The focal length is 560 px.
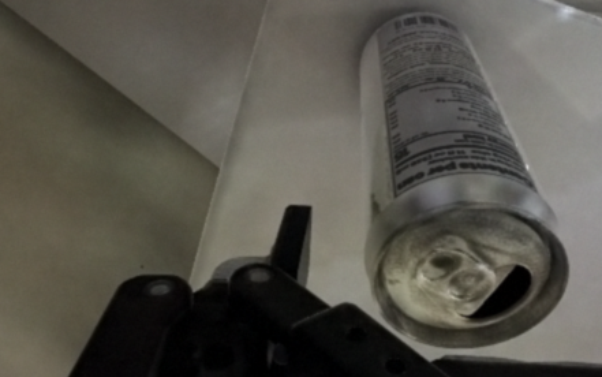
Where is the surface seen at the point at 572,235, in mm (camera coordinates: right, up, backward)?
(168, -29, -337)

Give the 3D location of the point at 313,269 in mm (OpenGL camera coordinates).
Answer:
(8, -53, -368)

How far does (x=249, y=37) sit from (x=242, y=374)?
52.6 cm

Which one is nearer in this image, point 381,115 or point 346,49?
point 381,115

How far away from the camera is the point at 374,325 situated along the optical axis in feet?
0.302

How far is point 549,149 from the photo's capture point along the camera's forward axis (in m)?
0.302

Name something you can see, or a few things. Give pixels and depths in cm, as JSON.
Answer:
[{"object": "silver can", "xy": [437, 284], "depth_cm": 15.2}]

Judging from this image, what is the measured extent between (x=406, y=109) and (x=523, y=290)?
68 mm

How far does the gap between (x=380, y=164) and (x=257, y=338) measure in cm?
7.8

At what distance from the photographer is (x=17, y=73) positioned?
60.3 centimetres

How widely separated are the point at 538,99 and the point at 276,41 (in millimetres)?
140

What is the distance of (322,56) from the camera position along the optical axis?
11.05 inches

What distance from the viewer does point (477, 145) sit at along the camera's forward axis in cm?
15.8

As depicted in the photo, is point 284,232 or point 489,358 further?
point 284,232

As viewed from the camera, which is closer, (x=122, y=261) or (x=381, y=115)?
(x=381, y=115)

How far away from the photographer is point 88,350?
0.302 ft

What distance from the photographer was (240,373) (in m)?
0.116

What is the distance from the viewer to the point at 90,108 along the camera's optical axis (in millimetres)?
648
